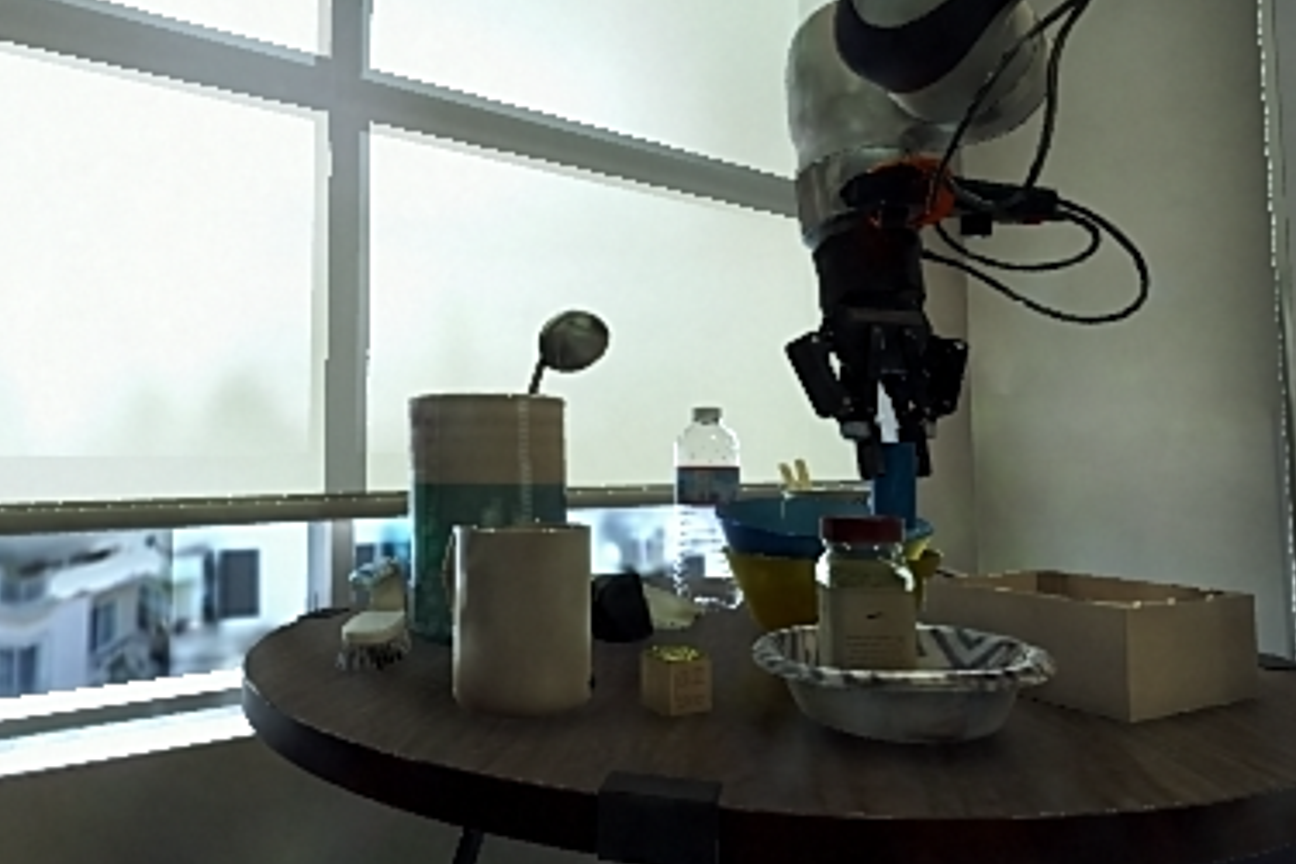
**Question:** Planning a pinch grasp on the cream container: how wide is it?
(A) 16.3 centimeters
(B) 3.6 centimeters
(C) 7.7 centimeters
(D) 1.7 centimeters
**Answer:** (C) 7.7 centimeters

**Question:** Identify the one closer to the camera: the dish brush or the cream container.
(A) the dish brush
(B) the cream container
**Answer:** (B) the cream container

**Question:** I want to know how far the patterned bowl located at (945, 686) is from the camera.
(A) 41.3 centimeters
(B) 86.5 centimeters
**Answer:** (A) 41.3 centimeters

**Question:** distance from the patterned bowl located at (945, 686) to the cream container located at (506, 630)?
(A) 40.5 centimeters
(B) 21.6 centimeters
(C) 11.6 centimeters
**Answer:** (B) 21.6 centimeters

